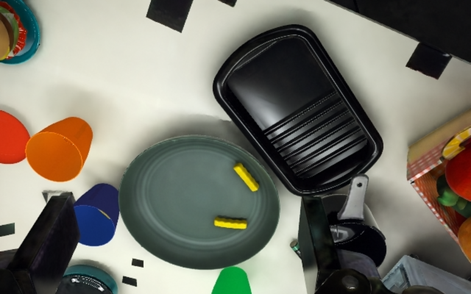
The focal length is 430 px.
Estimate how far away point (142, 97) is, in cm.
61.4
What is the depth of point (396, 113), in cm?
60.4
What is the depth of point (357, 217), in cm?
60.3
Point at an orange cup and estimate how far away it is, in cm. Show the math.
Pixel: (45, 148)
Edge pixels: (33, 169), (92, 132)
Size in the image = √((92 − 33)² + (169 − 132)²) = 70 px
Real size ≈ 9.6 cm
Depth = focal length × real size / size in the image = 430 × 9.6 / 70 = 59.0 cm
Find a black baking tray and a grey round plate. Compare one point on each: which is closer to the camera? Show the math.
Black baking tray: at (277, 110), depth ≈ 60.8 cm
Grey round plate: at (177, 202), depth ≈ 68.8 cm
Comparison: 60.8 < 68.8
Closer: black baking tray
